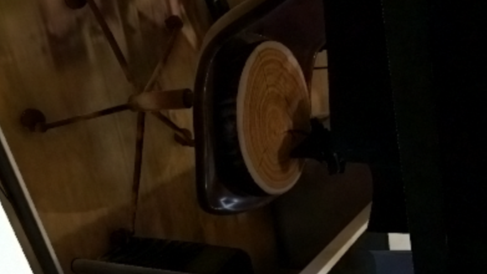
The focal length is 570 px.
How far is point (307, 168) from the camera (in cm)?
225.0
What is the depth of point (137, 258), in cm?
157.7
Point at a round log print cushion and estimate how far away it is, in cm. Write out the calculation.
Location: (250, 132)
Edge pixels: (262, 39), (262, 196)
Size in the image = 196 - 39 = 157 px
True size ≈ 35.1 cm
Depth = focal length × true size / size in the image = 570 × 35.1 / 157 = 127.4 cm
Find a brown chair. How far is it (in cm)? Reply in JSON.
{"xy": [254, 20], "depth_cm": 111.9}
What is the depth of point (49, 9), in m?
1.47
